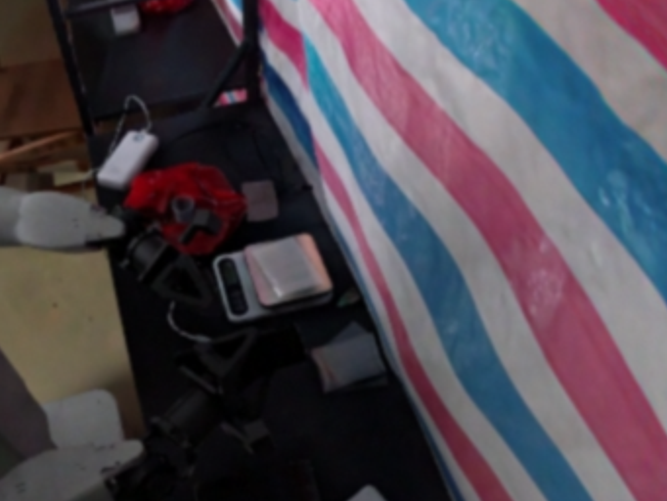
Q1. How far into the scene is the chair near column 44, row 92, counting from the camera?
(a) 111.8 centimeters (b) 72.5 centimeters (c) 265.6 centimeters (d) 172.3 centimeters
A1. d

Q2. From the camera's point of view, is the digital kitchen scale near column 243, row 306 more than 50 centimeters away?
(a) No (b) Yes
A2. b

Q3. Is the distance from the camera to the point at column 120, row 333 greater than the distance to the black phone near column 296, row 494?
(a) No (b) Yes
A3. b

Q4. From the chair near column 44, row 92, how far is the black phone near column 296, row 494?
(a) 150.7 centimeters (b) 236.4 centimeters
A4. a

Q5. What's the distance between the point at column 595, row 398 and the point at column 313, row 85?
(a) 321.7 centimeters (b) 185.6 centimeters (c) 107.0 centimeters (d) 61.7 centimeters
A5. d

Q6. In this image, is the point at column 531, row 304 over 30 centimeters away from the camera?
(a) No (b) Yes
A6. b

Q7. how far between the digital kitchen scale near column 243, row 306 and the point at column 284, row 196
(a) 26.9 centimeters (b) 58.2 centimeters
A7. a

